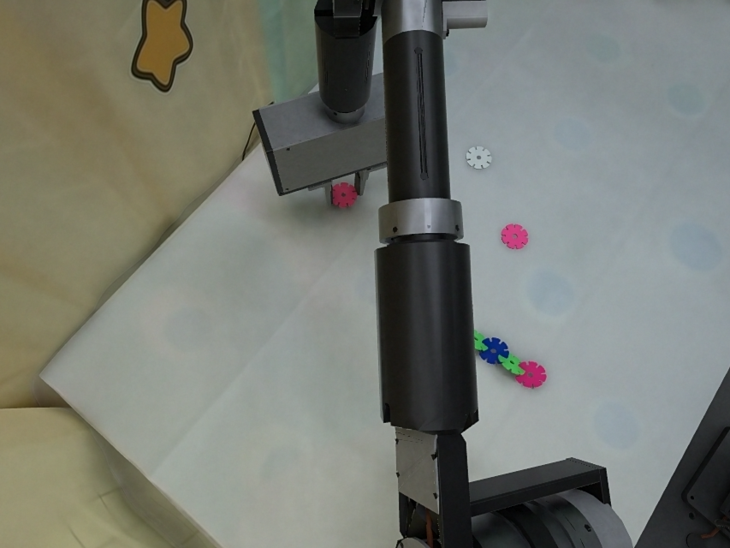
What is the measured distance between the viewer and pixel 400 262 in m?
0.244

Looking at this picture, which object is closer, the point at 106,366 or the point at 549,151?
the point at 106,366

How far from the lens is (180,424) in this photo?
496 millimetres

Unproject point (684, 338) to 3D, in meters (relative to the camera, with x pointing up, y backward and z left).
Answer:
(-0.074, -0.554, -0.363)

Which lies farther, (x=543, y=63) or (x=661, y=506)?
(x=661, y=506)

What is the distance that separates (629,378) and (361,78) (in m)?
0.438

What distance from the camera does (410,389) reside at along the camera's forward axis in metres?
0.238

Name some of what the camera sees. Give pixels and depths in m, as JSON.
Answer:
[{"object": "pink snowflake block", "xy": [539, 375], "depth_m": 0.515}]

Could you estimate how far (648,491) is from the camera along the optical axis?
503 mm

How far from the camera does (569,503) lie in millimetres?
291

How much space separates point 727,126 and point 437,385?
2.130 ft

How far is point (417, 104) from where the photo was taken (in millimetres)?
256

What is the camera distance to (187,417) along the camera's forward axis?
49.8 cm

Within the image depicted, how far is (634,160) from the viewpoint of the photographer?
62.0 centimetres

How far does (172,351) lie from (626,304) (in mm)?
523

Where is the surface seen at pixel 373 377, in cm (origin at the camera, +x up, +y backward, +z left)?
(-11.4, -52.2, -0.9)

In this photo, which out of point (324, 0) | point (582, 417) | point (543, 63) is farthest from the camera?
point (543, 63)

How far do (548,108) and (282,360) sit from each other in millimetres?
475
